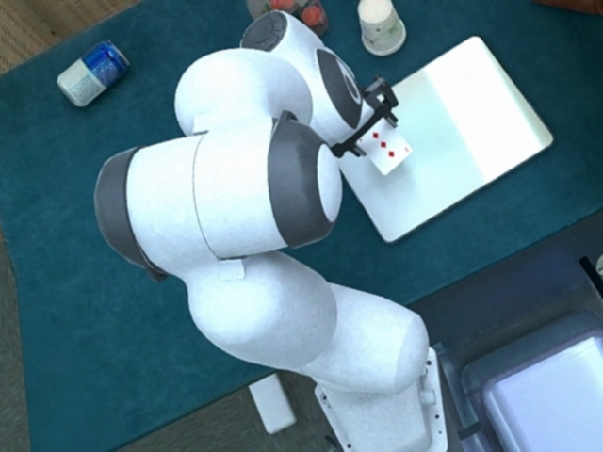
Operator: What's the z-distance of the surface at (289, 278) from the camera? Report lengths in feet. Round it. Return JSON.
Robot: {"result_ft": 3}
Operator: Estimate the real-world distance between the surface at (431, 169) and the surface at (289, 278). Report lengths in feet. Round it. Return JSON.
Robot: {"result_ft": 2}
Operator: How far does the surface at (109, 395) lie from the point of view of this shot? Report lengths in feet. Round it. Return JSON.
Robot: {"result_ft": 5}
